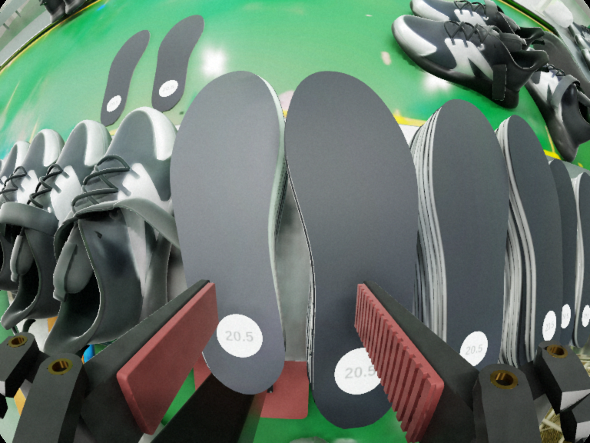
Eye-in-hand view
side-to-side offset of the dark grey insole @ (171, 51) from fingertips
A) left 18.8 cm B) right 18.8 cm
A
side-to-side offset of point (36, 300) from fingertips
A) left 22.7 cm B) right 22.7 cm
A
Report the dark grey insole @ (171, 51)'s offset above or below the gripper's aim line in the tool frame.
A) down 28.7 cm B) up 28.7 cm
B
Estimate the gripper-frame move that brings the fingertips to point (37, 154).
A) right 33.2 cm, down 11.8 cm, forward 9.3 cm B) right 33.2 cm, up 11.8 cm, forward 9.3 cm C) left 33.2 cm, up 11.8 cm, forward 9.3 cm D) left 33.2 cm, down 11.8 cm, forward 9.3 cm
C
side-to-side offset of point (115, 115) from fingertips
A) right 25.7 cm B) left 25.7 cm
B
